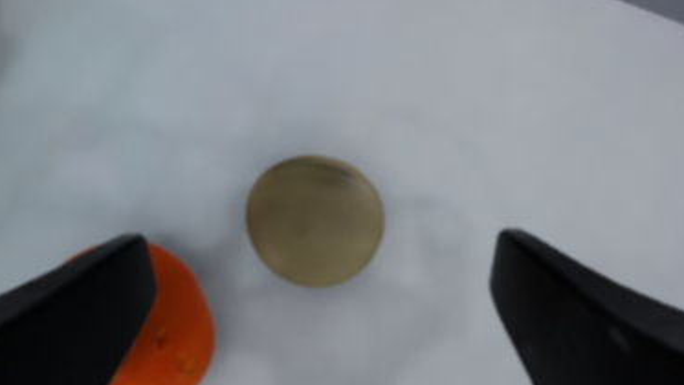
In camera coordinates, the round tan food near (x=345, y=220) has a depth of one hundred ninety-three millimetres.
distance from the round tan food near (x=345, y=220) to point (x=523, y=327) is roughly one hundred three millimetres
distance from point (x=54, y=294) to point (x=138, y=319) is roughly thirty-three millimetres
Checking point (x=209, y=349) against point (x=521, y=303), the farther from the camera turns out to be point (x=209, y=349).
